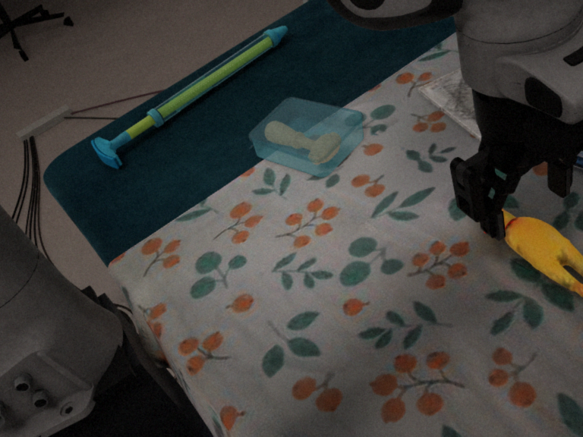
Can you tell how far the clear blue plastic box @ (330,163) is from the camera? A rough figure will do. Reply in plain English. 31 in, roughly.
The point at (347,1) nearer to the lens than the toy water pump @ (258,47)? yes
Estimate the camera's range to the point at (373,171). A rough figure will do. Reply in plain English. About 30 in.
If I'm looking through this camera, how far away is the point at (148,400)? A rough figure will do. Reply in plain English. 28 in, roughly.
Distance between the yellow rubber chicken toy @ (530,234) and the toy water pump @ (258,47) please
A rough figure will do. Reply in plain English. Best guess: 26 in.
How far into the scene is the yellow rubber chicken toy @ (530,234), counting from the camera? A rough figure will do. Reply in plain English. Somewhere near 23 in.
